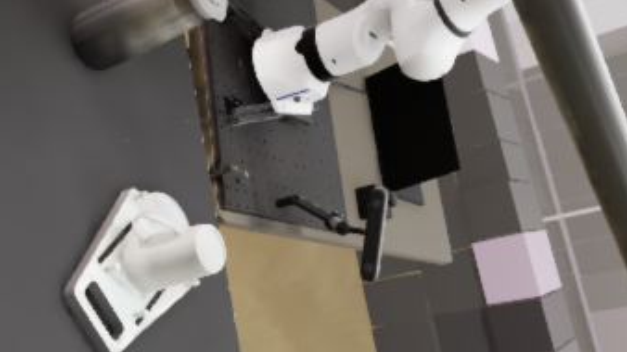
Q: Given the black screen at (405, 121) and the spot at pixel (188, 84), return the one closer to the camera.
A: spot at pixel (188, 84)
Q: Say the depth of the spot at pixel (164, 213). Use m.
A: 1.21
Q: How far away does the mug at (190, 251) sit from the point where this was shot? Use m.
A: 1.06
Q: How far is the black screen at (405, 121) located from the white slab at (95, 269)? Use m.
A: 1.19
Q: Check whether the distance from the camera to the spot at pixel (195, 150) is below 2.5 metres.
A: yes
